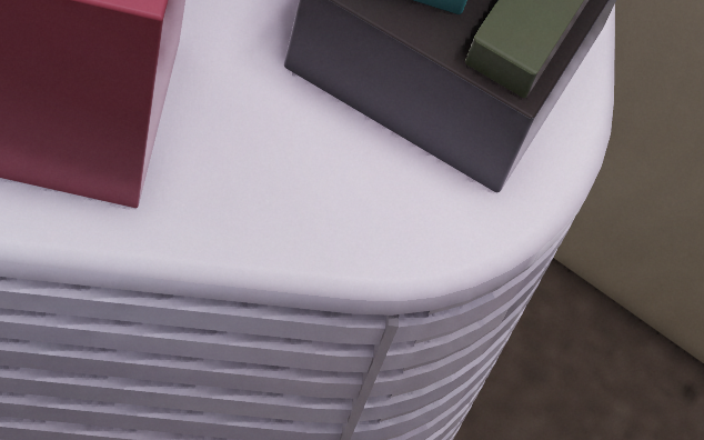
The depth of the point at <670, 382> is 118.4 centimeters.
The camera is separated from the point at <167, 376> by 58.1 centimeters.
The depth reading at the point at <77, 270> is 52.3 centimeters.
